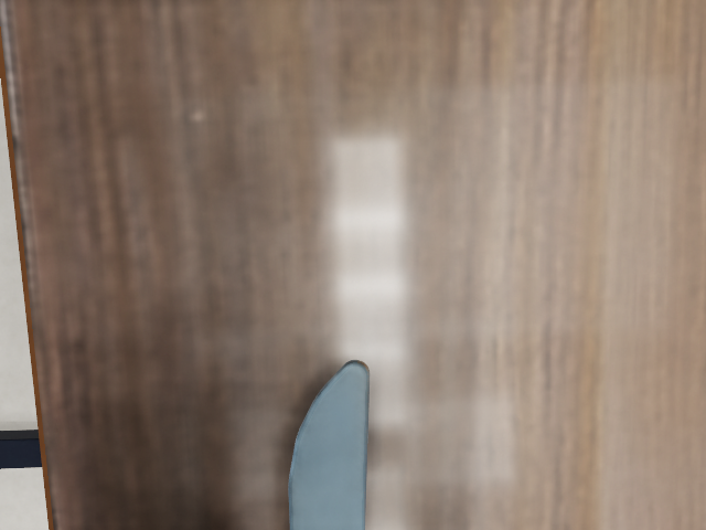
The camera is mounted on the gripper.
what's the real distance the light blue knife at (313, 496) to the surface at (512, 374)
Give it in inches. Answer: 2.1 in
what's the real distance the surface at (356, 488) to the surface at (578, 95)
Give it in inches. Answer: 3.9 in
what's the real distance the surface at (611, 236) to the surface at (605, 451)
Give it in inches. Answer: 2.0 in
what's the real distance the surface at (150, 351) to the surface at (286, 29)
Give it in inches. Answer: 3.0 in
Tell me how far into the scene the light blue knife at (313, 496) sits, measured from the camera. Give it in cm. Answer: 14.4 cm
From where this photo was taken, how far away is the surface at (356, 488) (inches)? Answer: 5.7 in
